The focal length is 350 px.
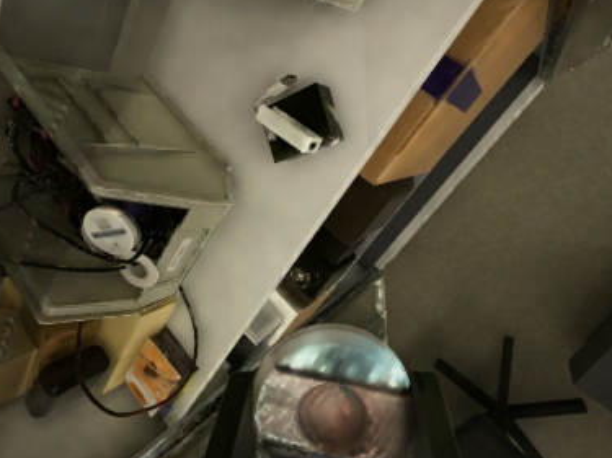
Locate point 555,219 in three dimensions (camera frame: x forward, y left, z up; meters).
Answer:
(1.128, -0.865, 0.034)

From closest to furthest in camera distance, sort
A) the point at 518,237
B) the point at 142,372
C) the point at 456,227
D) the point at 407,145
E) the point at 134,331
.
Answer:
1. the point at 407,145
2. the point at 134,331
3. the point at 142,372
4. the point at 518,237
5. the point at 456,227

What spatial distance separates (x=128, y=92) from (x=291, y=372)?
0.503 m

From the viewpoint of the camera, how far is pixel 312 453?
9.5 centimetres

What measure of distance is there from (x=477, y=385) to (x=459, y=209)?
72.1 cm

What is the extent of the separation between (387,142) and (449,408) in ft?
4.749

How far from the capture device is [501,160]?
1.180 meters

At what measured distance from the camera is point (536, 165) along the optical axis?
112.5cm

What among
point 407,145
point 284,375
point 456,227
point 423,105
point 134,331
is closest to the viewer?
point 284,375

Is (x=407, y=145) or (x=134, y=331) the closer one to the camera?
(x=407, y=145)

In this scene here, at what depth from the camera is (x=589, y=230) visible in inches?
42.57

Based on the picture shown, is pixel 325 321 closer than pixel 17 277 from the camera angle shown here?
No

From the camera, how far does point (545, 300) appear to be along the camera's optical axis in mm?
1201

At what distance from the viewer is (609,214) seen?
3.419 feet

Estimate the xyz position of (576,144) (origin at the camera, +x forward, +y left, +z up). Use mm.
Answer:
(1048, -892, 278)

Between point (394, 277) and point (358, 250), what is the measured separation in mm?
705

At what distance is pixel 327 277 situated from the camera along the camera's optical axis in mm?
773

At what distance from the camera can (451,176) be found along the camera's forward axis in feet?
3.712

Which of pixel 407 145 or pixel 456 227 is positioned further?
pixel 456 227

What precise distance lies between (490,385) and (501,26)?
1.421 meters

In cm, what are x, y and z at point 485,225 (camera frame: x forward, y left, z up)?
(125.8, -68.1, 1.4)

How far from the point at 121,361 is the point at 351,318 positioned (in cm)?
70.7

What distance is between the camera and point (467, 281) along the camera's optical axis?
133.9cm
